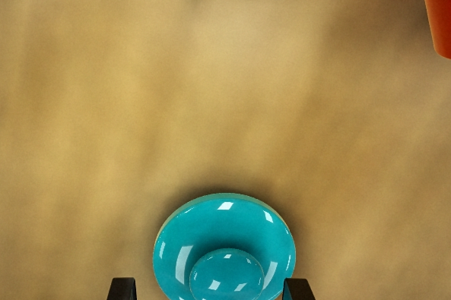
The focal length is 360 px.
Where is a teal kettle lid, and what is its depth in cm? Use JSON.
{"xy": [227, 273], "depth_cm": 12.6}
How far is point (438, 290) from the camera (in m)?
0.159
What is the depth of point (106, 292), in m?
0.160
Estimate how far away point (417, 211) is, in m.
0.144
